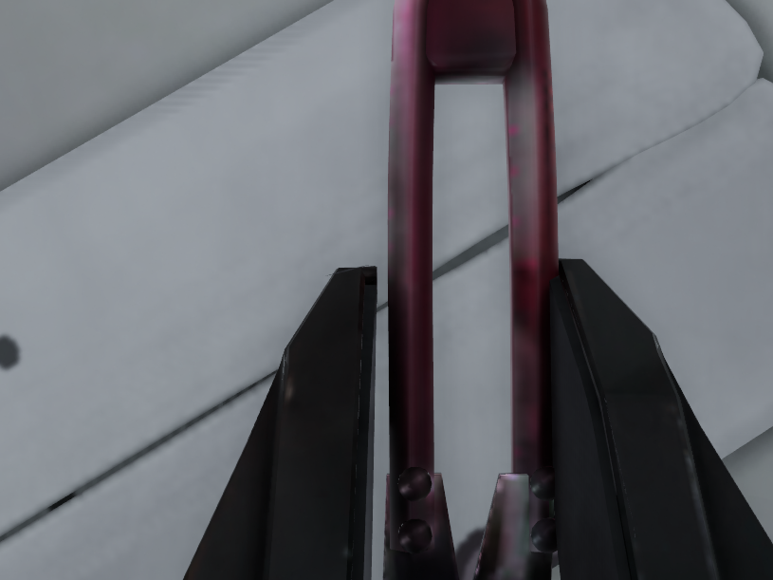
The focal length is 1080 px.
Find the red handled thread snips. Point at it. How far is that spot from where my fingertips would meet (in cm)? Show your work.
Where the fingertips would meet: pixel (468, 271), depth ≈ 13.0 cm
Red handled thread snips: pixel (436, 8), depth ≈ 12.9 cm
Forward = object depth - fingertip depth = 12.9 - 13.0 = -0.1 cm
Right of the fingertips ≈ -0.4 cm
Down from the fingertips ≈ -3.2 cm
Total distance = sqrt(forward^2 + right^2 + down^2) = sqrt((-0.1)^2 + (-0.4)^2 + (-3.2)^2) = 3.2 cm
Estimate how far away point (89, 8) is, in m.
0.190
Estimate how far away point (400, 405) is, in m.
0.122
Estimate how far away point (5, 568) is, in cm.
16.7
